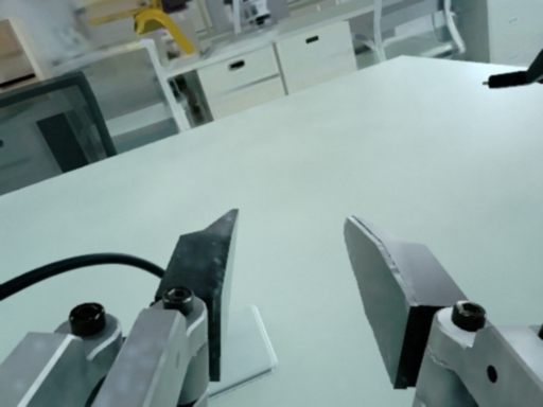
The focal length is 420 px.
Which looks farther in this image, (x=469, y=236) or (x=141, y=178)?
(x=141, y=178)

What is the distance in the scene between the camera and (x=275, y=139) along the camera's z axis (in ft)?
1.931

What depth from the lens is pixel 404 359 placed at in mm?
83

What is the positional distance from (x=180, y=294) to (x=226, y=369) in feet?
0.589

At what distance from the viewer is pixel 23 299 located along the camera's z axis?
0.377 metres

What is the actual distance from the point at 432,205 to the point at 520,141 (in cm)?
12.7

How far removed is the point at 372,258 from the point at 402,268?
0.045 feet

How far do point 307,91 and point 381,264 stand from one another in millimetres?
737

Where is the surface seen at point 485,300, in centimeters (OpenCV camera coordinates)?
(11.7, 5.3, 22.9)

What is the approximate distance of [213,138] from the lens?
68.6 centimetres

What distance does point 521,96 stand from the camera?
47.4 cm

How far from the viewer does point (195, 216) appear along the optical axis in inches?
17.02

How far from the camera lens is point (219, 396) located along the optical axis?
22.1cm

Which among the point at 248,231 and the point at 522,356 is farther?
the point at 248,231

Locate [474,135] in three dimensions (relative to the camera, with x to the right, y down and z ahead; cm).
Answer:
(20.4, -6.9, 41.9)

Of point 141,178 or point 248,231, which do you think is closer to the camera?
point 248,231

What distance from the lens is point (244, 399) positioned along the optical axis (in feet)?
0.708
